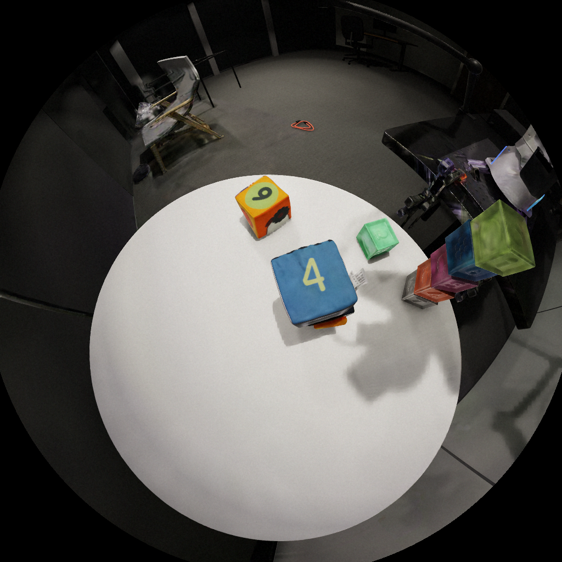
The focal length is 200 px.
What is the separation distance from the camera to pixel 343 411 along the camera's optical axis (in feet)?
0.998

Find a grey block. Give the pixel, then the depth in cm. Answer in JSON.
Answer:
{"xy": [407, 294], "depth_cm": 32.8}

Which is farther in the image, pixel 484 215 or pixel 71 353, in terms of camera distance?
pixel 71 353

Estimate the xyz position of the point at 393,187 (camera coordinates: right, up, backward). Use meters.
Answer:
(0.819, 0.682, -1.220)

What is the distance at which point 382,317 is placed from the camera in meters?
0.340

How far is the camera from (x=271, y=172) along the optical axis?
1.398 m

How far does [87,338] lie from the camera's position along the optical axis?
55.9 centimetres

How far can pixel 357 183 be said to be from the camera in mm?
1266

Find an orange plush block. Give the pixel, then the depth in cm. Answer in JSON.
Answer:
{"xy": [265, 214], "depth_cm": 34.7}

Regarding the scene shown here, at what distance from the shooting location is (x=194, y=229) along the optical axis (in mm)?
447

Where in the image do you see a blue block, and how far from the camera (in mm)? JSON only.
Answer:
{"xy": [466, 264], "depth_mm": 154}

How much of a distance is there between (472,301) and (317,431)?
1.359 metres

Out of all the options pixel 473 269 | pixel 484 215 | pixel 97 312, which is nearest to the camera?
pixel 484 215

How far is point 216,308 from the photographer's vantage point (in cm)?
38.7

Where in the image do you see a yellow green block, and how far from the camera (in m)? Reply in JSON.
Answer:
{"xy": [500, 242], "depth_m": 0.103}

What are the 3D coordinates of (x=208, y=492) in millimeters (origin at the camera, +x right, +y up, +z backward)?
(-171, -500, -270)

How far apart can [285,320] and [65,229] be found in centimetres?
121.3

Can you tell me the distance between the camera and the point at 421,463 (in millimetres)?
234

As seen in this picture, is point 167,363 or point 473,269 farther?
point 167,363

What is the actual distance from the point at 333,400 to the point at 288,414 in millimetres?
86

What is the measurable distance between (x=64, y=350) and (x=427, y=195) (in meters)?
1.220
